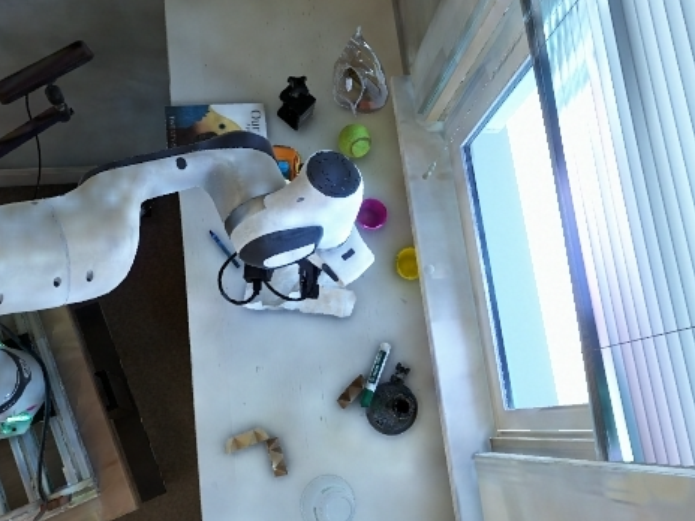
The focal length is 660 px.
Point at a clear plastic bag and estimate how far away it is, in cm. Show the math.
Location: (352, 54)
Endpoints: (347, 41), (367, 113)
Span in the image = sqrt((367 - 347)^2 + (113 - 41)^2) = 75 px
True span ≈ 13.9 cm
Distance from the camera = focal length * true span / span in the image = 660 * 13.9 / 75 = 122.3 cm
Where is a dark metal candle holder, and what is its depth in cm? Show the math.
Location: (393, 418)
Endpoints: (381, 432), (404, 386)
Span in the image = sqrt((404 - 381)^2 + (432 - 386)^2) = 51 px
True span ≈ 9.1 cm
Distance from the camera = focal length * true span / span in the image = 660 * 9.1 / 51 = 117.8 cm
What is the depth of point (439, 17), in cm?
108.4
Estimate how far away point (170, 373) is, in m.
2.15
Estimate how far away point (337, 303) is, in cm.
116.1
